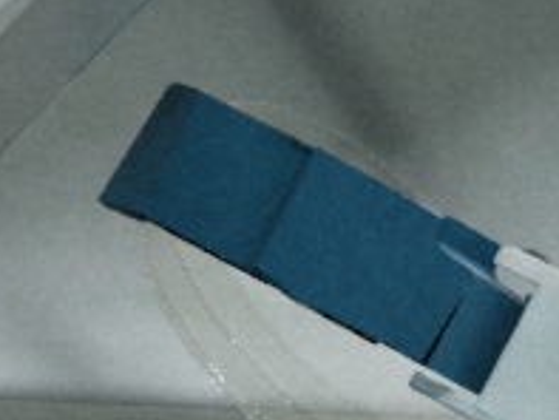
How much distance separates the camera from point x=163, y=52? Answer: 1.43 m
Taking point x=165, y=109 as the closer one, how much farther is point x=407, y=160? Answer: 0.23 m
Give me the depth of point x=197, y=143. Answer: 1.22 m
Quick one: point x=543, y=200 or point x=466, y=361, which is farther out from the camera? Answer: point x=543, y=200
